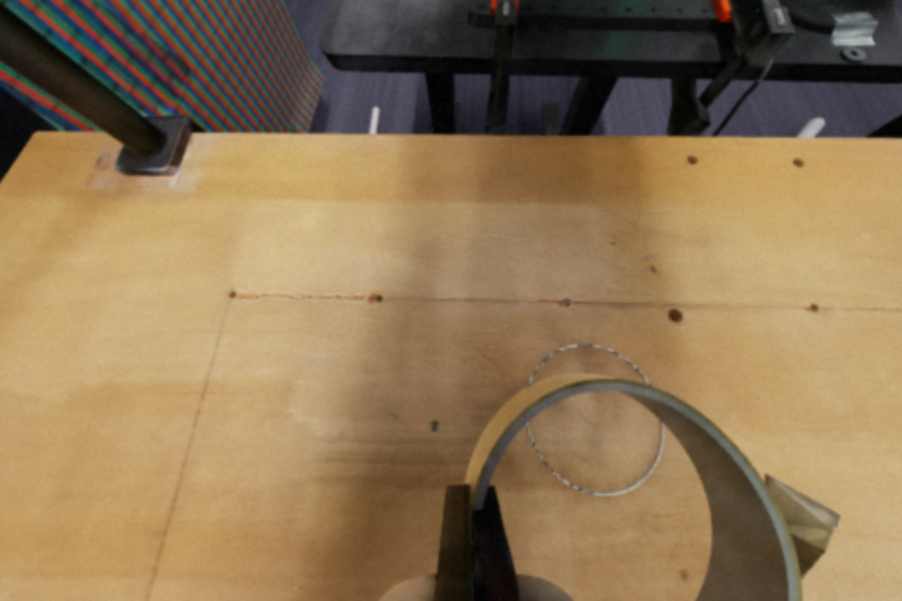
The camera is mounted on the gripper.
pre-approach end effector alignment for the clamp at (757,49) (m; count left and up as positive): [-0.252, 0.271]
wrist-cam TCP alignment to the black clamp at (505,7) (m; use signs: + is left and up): [-0.035, 0.306]
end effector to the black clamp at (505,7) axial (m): 0.152
